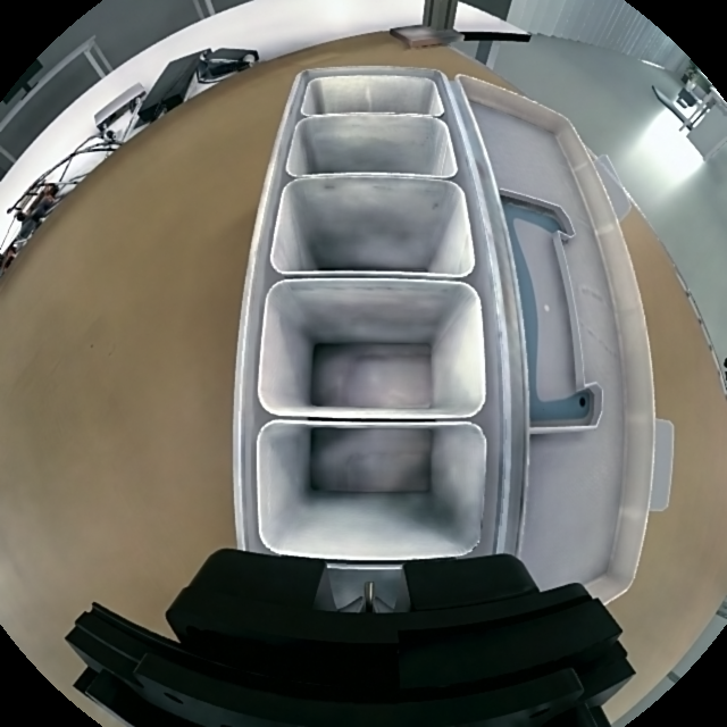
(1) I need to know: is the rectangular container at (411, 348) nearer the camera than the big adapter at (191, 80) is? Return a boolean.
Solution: true
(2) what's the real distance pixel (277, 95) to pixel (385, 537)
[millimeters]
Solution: 457 millimetres
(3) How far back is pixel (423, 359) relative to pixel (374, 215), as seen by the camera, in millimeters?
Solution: 48 millimetres
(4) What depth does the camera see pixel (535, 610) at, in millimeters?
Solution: 26 millimetres
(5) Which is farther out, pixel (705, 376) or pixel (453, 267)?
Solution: pixel (705, 376)
